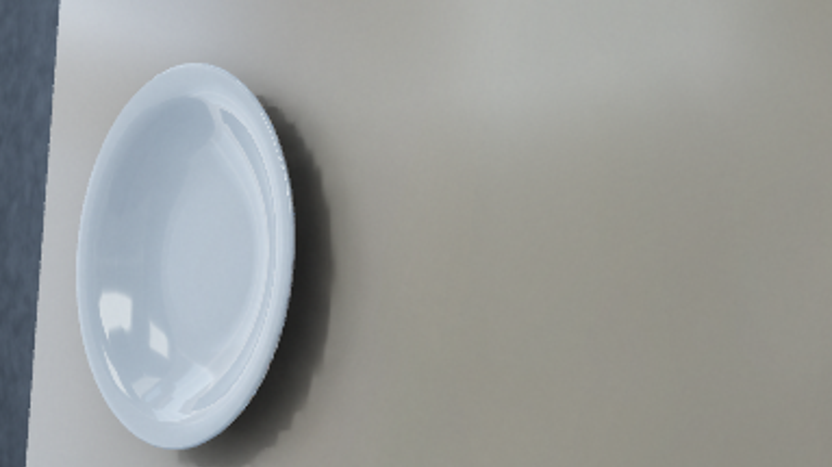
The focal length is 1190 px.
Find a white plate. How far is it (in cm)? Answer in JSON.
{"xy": [194, 311], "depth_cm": 55.0}
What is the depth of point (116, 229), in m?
0.575
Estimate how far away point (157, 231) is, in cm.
56.9
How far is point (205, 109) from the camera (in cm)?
52.5
